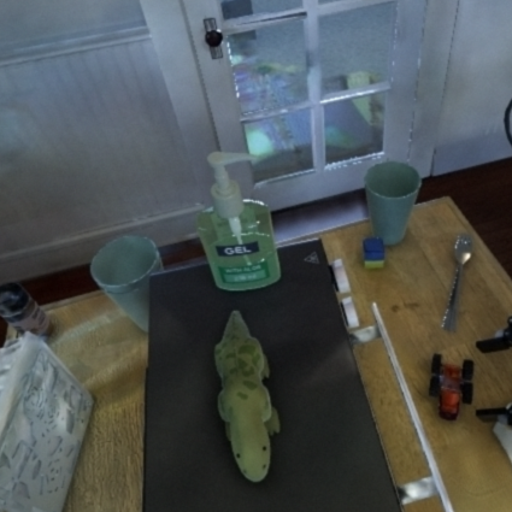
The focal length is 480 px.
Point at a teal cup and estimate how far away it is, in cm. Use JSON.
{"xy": [389, 211], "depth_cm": 74.6}
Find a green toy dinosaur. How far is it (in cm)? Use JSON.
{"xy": [252, 429], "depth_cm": 37.7}
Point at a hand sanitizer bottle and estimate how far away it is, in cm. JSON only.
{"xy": [231, 252], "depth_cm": 46.9}
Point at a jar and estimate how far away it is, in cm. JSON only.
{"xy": [15, 304], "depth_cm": 66.1}
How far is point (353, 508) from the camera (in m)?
0.377
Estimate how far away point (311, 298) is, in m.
0.513
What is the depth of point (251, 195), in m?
2.035
